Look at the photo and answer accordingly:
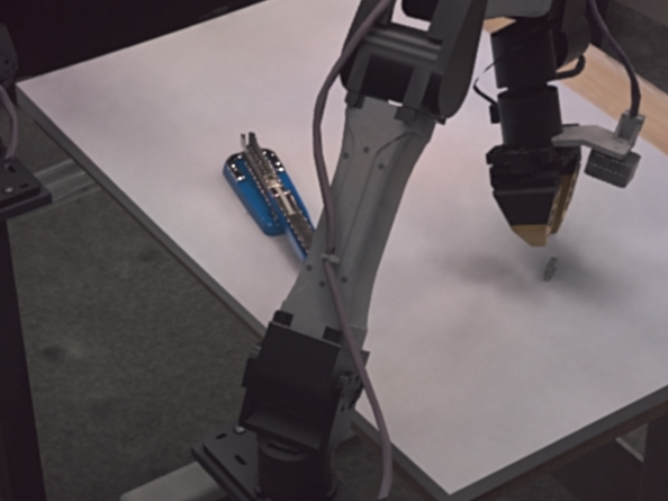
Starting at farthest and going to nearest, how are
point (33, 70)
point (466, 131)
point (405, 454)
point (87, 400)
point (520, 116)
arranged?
point (33, 70) > point (87, 400) > point (466, 131) > point (520, 116) > point (405, 454)

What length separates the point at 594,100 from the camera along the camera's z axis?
2109mm

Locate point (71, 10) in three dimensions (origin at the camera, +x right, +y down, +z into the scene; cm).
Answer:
(-45.8, -41.8, 331.9)

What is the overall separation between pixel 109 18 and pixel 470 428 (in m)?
1.89

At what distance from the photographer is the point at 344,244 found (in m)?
1.50

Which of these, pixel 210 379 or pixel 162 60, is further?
pixel 210 379

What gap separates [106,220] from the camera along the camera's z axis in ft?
9.91

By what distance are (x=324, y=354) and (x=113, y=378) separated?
125.7 centimetres

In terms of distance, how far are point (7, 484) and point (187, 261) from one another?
0.53 metres

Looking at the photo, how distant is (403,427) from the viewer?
165.0cm

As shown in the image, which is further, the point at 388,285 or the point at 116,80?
the point at 116,80

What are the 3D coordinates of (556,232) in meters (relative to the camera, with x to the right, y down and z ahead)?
(0.213, -0.017, 1.823)

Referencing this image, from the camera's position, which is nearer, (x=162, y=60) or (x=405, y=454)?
(x=405, y=454)

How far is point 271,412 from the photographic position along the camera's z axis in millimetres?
1546

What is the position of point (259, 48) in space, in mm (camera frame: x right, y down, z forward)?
(-86, -230, 2176)

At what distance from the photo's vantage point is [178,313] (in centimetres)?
282.8

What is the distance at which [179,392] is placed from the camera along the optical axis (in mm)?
2684

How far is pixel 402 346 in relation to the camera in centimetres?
174.1

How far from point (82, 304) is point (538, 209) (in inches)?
48.78

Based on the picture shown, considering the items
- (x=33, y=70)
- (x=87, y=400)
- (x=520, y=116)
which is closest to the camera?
(x=520, y=116)

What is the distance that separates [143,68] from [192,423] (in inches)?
25.97

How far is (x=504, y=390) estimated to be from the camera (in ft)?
5.54

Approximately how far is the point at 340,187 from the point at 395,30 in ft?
0.43
